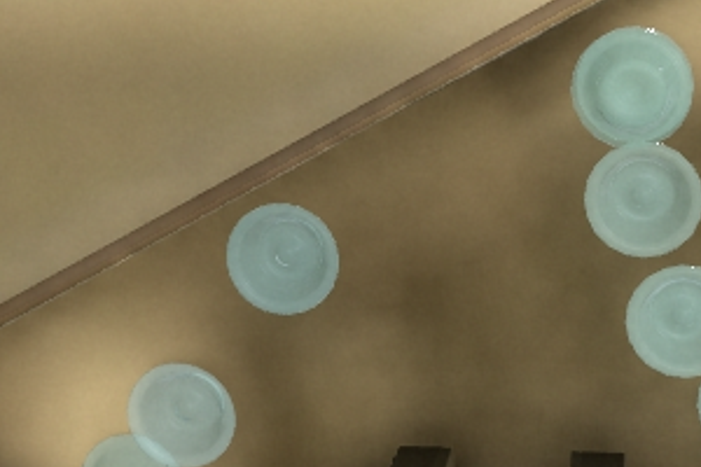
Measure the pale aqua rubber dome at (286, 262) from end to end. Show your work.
Actual size ~ 1.3 cm
Endpoints: (243, 219), (322, 298)
Size in pixels = sqrt((322 - 243)**2 + (298 - 219)**2) = 112 px
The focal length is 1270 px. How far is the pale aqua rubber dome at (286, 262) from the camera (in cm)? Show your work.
Depth = focal length * actual size / size in pixels = 1270 * 1.3 / 112 = 14.7 cm
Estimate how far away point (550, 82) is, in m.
0.150
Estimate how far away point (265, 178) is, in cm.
11.2
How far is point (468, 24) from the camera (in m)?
0.108
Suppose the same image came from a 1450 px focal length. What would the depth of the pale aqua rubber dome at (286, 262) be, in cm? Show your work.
Depth = focal length * actual size / size in pixels = 1450 * 1.3 / 112 = 16.8 cm
